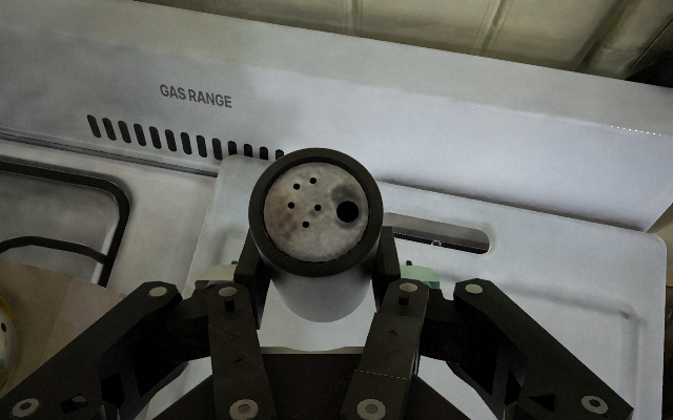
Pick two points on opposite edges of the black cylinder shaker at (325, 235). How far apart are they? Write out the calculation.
Physical span ≈ 3.6 cm
Edge pixels: (248, 219), (377, 247)
Span in the image = √((377 − 248)² + (247 − 219)²) = 132 px
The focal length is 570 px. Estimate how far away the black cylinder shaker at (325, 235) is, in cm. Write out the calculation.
Distance = focal length × physical span ÷ span in the image = 570 × 3.6 ÷ 132 = 15.5 cm
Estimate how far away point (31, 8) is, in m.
0.34
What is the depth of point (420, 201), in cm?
36.2
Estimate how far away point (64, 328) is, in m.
0.29
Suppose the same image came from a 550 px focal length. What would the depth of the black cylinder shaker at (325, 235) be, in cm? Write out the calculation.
Distance = focal length × physical span ÷ span in the image = 550 × 3.6 ÷ 132 = 15.0 cm
